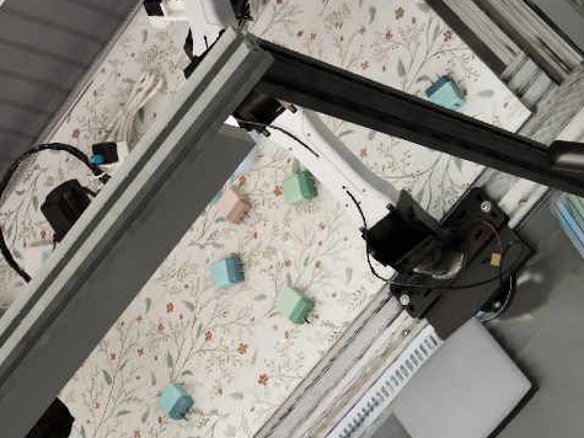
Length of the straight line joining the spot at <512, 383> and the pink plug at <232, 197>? 0.56 metres or so.
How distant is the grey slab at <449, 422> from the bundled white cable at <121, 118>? roughly 0.81 metres
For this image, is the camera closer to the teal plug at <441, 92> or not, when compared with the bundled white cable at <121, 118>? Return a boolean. True
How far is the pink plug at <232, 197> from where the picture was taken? It's about 2.20 metres away.
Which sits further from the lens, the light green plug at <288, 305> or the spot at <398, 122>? The light green plug at <288, 305> is farther.
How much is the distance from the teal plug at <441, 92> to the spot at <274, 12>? Looks like 0.37 metres.
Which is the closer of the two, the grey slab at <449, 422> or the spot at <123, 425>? Should be the grey slab at <449, 422>.
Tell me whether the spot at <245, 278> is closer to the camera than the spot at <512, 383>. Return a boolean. False
